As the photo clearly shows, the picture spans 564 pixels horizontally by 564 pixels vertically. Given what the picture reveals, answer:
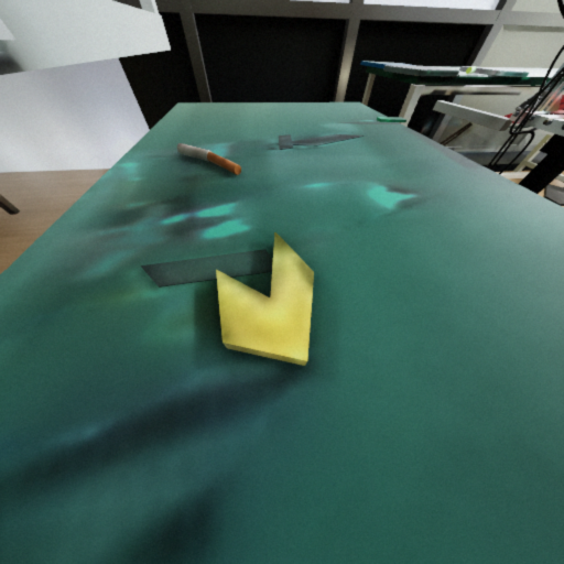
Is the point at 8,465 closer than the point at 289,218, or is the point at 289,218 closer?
the point at 8,465

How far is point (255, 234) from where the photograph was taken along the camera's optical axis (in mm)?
175

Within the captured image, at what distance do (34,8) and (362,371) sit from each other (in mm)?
480

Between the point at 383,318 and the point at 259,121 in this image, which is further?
the point at 259,121

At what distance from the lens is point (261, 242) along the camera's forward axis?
0.17 m

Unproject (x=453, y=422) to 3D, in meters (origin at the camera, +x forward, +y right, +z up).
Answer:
(0.090, 0.083, -0.068)

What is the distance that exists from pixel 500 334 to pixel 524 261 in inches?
3.72

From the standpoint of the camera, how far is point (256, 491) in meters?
0.07

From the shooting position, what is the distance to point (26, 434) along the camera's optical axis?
0.09 m

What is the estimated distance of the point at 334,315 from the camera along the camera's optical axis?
124 millimetres

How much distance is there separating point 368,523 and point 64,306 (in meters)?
0.20

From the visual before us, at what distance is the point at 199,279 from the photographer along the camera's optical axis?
138 mm

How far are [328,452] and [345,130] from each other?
0.51 meters

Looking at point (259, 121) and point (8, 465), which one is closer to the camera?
point (8, 465)

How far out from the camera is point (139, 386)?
97 mm

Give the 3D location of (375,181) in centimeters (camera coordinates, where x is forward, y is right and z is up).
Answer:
(24.7, 12.4, 13.4)

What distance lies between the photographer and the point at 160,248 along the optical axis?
16.1cm
